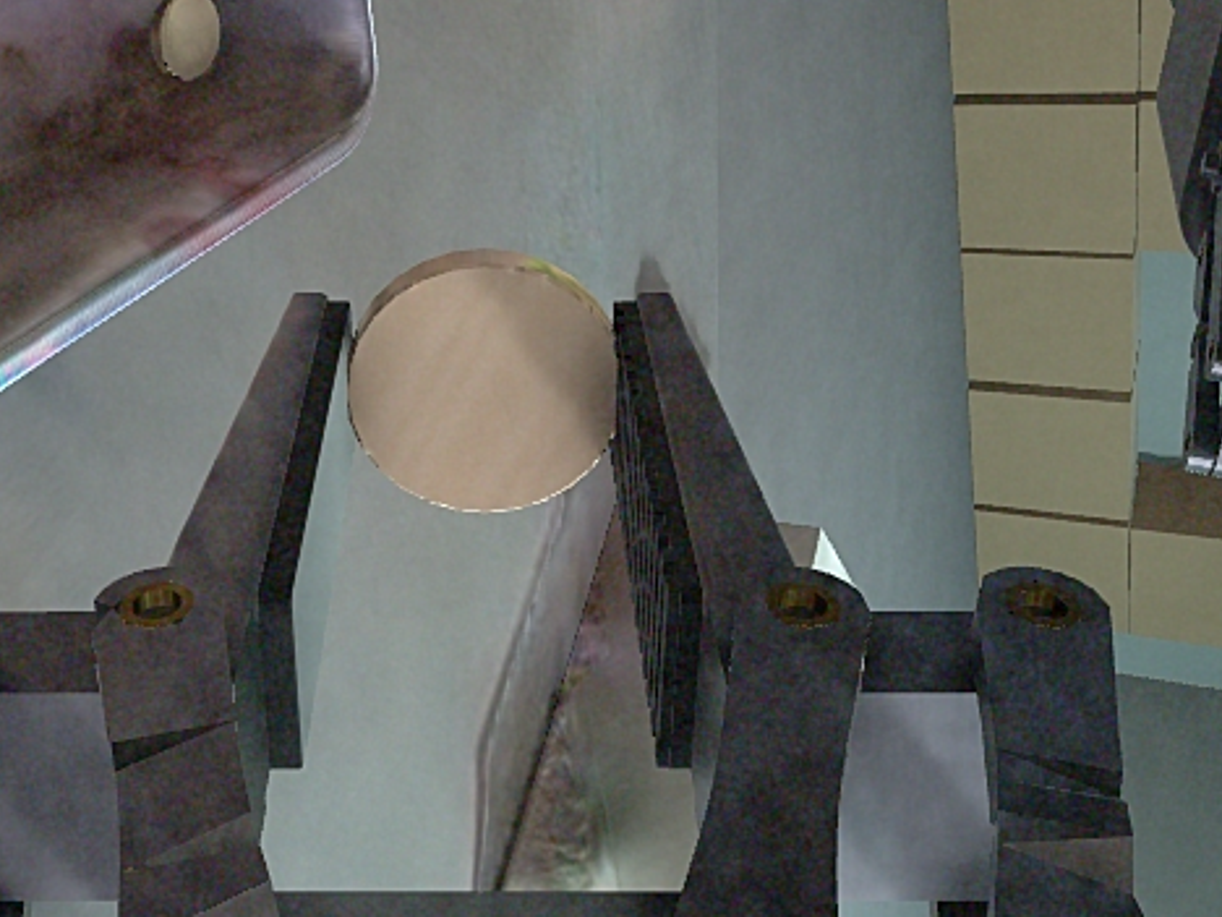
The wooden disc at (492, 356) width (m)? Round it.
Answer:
Roughly 0.03 m.
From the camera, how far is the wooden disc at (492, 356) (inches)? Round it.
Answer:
Around 7 in.
